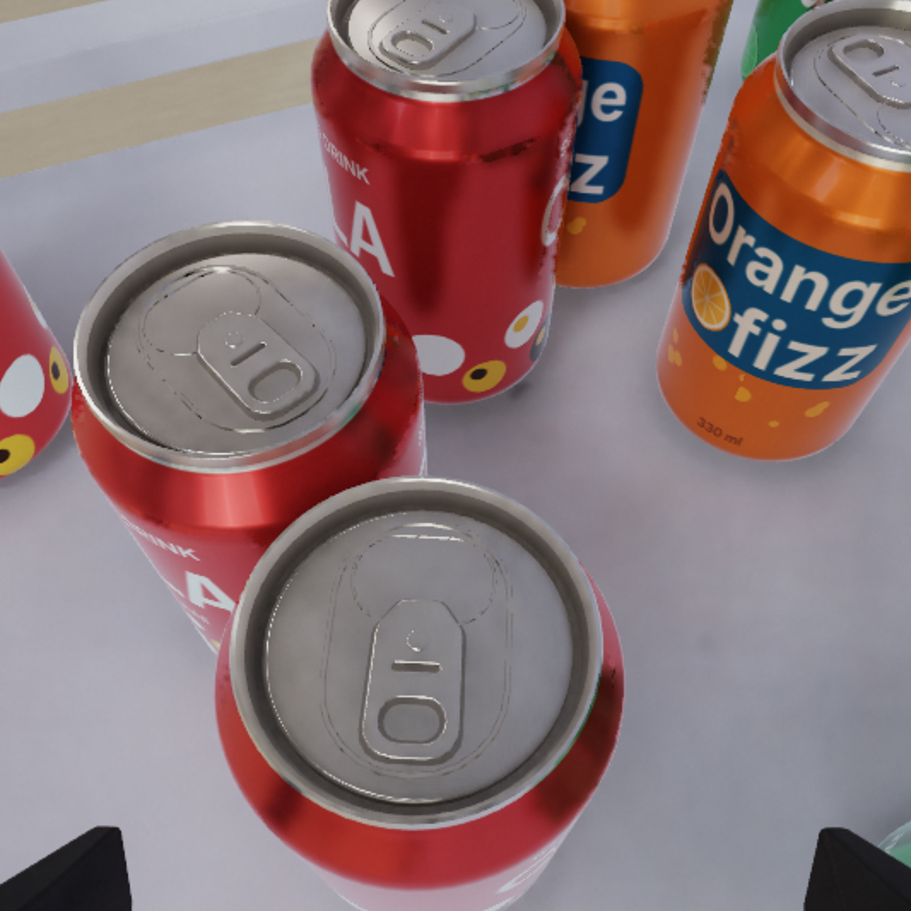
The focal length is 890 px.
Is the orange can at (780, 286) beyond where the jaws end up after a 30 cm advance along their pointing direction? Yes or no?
no
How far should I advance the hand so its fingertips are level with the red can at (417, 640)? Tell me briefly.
2.9 cm along the approach axis.
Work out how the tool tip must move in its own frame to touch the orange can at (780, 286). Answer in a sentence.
The TCP reaches the orange can at (780, 286) after a tool-frame translation of 7.4 cm to the right, 5.3 cm up and 13.3 cm forward.
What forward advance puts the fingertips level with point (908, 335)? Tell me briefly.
14.6 cm forward.
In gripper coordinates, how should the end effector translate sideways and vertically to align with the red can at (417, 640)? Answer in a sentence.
The in-plane displacement from the gripper axis to the red can at (417, 640) amounts to 0.7 cm to the left and 1.5 cm up.
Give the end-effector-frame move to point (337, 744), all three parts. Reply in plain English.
1.8 cm to the left, 0.5 cm up and 1.9 cm forward in the hand's frame.
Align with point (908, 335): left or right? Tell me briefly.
Right.
